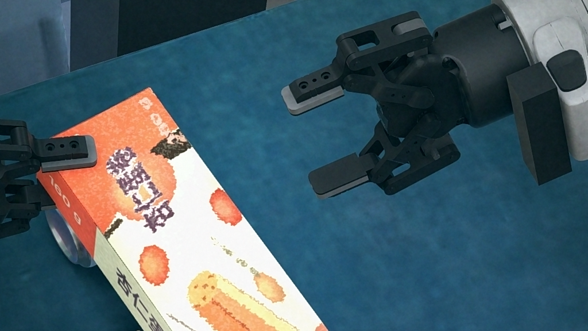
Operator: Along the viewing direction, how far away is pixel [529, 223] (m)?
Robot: 1.80 metres.
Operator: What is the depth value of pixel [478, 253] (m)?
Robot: 1.79 metres.
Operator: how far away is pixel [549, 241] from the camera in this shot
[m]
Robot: 1.80 metres.
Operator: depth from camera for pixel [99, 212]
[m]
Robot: 1.53 metres.
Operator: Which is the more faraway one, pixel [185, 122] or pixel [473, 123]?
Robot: Pixel [185, 122].
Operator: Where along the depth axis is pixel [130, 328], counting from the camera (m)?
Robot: 1.73 metres.
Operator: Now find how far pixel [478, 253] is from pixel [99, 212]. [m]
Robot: 0.37 metres.
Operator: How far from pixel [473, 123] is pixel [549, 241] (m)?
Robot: 0.25 metres.
